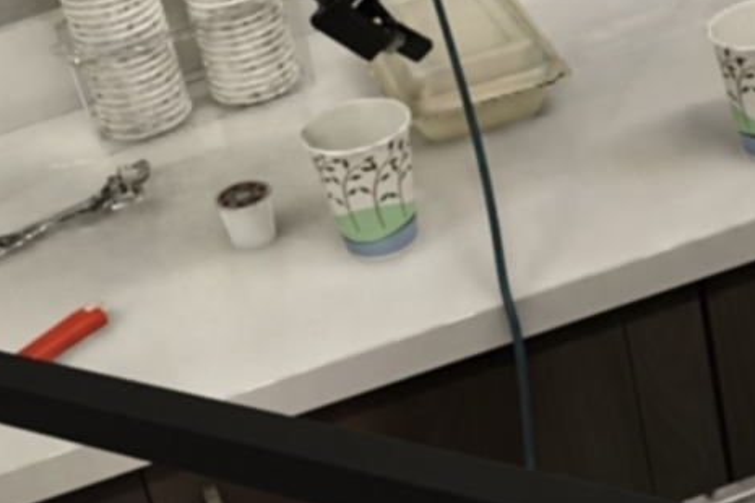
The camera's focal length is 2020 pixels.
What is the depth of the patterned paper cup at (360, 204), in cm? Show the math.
Real size ≈ 13.3 cm
Edges: (353, 100), (364, 262)
Apparent size = √((364 - 353)² + (262 - 100)²) = 162 px
Distance = focal length × real size / apparent size = 2020 × 13.3 / 162 = 165.8 cm
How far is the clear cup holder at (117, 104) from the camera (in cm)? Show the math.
Real size ≈ 22.3 cm
Edges: (78, 90), (301, 15)
Apparent size = √((301 - 78)² + (90 - 15)²) = 235 px
Distance = focal length × real size / apparent size = 2020 × 22.3 / 235 = 191.7 cm
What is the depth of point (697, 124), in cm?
170.4
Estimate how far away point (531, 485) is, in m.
0.739
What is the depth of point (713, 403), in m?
1.646
